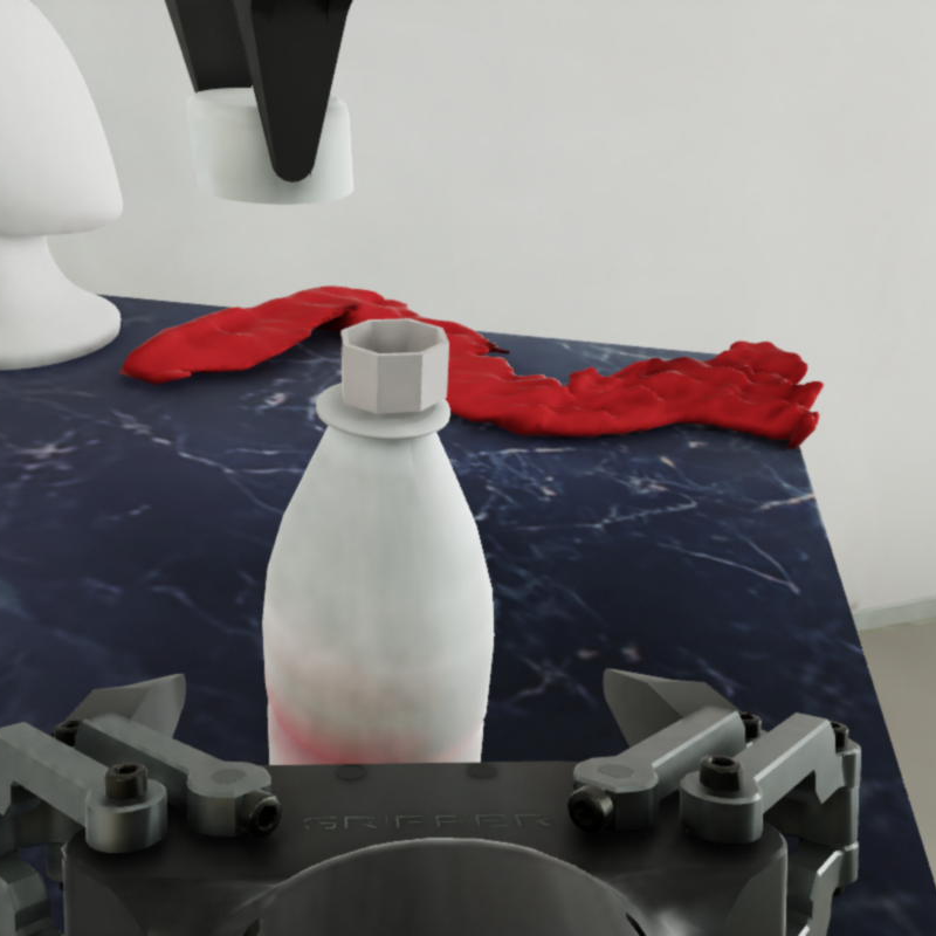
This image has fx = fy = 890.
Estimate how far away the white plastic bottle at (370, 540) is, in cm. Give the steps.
True span ≈ 5.4 cm
Opposite edges: (275, 542), (479, 539)
Span in the image = √((479 - 275)² + (542 - 539)²) = 204 px
Depth = focal length × true span / span in the image = 890 × 5.4 / 204 = 23.6 cm
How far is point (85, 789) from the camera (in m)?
0.117
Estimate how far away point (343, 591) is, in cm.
21.8
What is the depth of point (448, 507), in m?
0.221
